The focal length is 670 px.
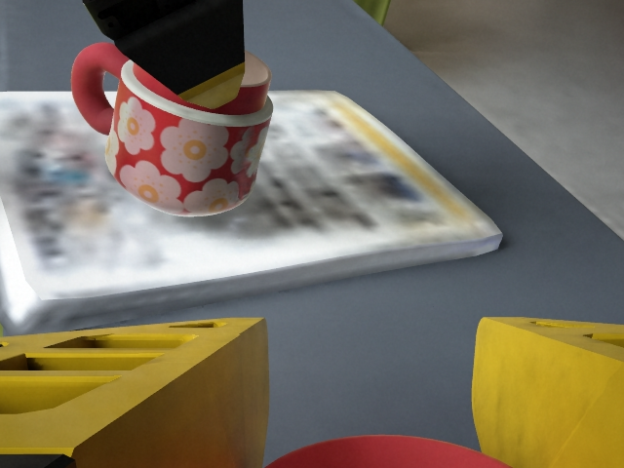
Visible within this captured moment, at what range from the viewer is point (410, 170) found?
0.549m

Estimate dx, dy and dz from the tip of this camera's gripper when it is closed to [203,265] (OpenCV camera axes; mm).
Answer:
(-72, 1, 307)

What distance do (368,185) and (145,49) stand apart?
9.75 inches

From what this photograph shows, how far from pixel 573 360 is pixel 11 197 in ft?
1.367

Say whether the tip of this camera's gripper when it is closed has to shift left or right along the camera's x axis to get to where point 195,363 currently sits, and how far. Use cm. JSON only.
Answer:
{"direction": "left", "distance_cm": 1.6}

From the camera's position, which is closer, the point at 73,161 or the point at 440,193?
the point at 73,161

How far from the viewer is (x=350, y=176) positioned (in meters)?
0.522

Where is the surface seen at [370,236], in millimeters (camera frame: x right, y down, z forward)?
(39, 2, 455)

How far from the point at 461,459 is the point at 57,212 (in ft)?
1.272

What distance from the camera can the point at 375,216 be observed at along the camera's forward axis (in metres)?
0.479

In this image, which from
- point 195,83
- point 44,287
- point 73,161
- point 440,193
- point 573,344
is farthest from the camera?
point 440,193

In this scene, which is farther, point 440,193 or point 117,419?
point 440,193

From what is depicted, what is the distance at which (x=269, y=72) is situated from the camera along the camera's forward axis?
392 millimetres

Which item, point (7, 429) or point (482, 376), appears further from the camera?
point (482, 376)

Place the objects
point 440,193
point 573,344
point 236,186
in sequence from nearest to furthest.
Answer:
point 573,344
point 236,186
point 440,193

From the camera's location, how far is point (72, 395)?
4.3cm

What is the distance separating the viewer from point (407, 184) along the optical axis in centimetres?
52.8

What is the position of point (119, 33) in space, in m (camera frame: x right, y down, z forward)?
(-0.086, -0.089, 0.301)

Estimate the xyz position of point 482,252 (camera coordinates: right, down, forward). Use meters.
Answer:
(0.126, 0.013, 0.495)

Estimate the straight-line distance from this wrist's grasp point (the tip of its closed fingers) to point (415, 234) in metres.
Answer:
0.385

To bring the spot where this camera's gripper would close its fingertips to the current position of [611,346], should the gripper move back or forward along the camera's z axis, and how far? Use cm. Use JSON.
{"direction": "back", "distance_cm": 3.3}

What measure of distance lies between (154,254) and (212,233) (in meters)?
0.044

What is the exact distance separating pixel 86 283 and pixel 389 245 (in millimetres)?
195

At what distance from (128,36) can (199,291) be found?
5.85 inches

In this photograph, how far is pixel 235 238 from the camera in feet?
1.398

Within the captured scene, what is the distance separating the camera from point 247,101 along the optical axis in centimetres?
36.9

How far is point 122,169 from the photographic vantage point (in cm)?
38.2
